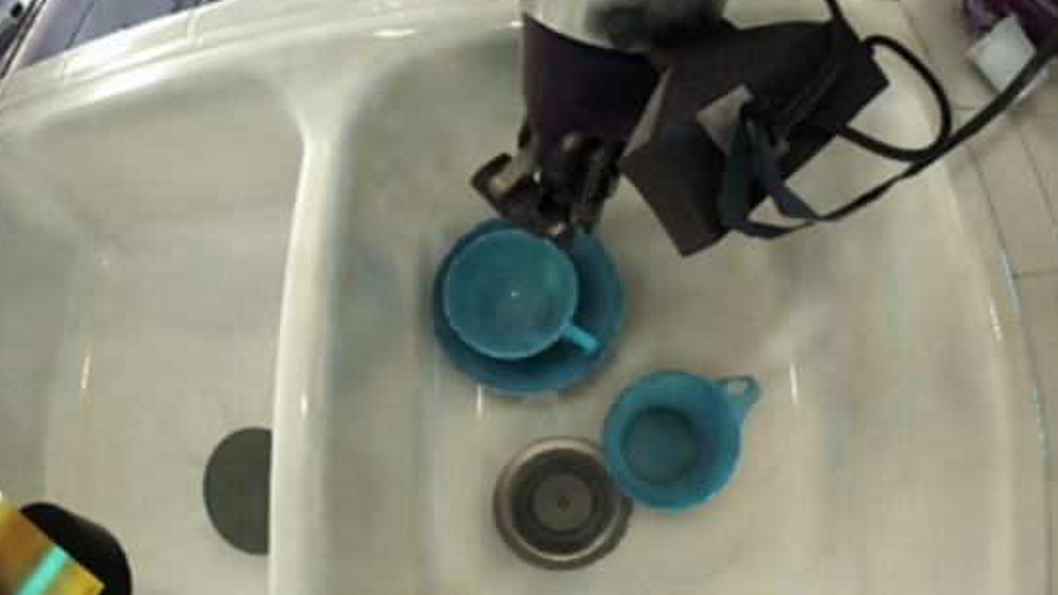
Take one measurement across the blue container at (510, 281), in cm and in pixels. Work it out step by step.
Physical size ≈ 10.0 cm
Opposite edges: (444, 299), (577, 289)
Apparent size = √((577 − 444)² + (299 − 289)²) = 133 px
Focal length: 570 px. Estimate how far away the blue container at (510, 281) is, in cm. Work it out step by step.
Distance from the camera = focal length × physical size / apparent size = 570 × 10.0 / 133 = 42.9 cm
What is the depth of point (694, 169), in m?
0.156
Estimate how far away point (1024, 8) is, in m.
0.233
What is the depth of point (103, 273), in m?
0.529
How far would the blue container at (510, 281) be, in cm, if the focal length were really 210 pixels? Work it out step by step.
Distance from the camera = focal length × physical size / apparent size = 210 × 10.0 / 133 = 15.8 cm
